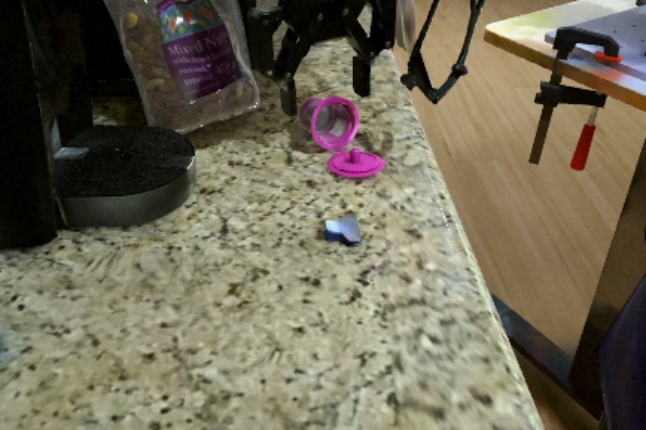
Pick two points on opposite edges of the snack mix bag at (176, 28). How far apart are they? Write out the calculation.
Physical size: about 13.2 cm
Endpoints: (120, 44), (240, 12)
Size in pixels = sqrt((240 - 120)^2 + (44 - 12)^2) = 124 px
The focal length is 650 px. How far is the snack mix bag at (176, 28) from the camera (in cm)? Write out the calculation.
Depth = focal length * physical size / size in pixels = 650 * 13.2 / 124 = 69.2 cm
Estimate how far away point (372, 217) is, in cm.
54.1
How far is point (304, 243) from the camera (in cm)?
51.5
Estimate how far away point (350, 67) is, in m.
0.797
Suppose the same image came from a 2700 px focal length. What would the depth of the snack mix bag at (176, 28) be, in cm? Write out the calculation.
Depth = focal length * physical size / size in pixels = 2700 * 13.2 / 124 = 287.4 cm
